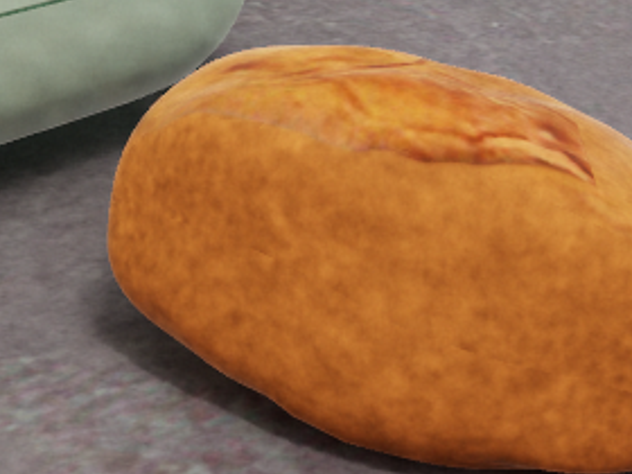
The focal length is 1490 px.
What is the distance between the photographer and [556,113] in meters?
0.21

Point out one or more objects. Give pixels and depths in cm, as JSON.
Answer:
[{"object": "orange brown food", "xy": [312, 183], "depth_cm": 20.1}]

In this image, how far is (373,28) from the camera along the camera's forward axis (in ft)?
1.21

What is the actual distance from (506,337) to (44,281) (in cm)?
9.1

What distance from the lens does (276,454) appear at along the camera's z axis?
0.702 feet

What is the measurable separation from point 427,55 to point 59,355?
152 millimetres

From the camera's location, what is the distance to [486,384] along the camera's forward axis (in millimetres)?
198

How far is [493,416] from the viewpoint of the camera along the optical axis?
199 millimetres

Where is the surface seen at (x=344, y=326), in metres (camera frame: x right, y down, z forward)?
(0.004, 0.012, 0.203)

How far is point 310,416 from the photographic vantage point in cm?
21.0

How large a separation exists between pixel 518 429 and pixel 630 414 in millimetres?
15

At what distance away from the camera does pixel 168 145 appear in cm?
20.9

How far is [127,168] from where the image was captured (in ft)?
0.71

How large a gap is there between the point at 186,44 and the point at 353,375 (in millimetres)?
102

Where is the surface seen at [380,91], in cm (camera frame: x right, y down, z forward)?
(0.9, -2.0, 20.6)
